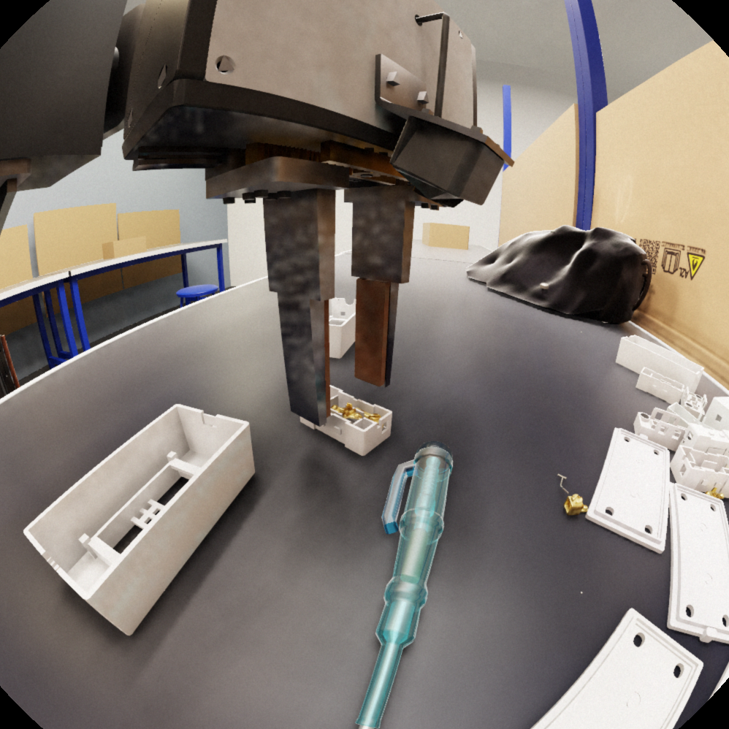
Q1. depth from camera for the long white plate at (636, 506)
Report lengths in cm.
A1. ~9.0 cm

Q2. Please report the distance between the lens and the white housing at (172, 451). Report lengths in cm.
A2. ~10.8 cm

Q3. Estimate how far from the lens the black bag at (620, 278) is. Report lengths in cm.
A3. ~30.3 cm

